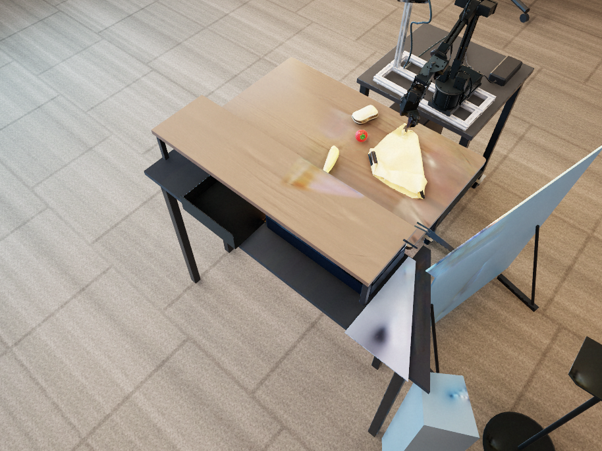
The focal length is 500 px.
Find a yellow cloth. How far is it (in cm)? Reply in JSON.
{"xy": [404, 148], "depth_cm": 156.9}
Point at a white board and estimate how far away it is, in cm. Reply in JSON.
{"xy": [383, 315], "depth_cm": 127.2}
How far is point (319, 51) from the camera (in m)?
3.122
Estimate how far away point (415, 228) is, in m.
1.279
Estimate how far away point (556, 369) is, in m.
1.887
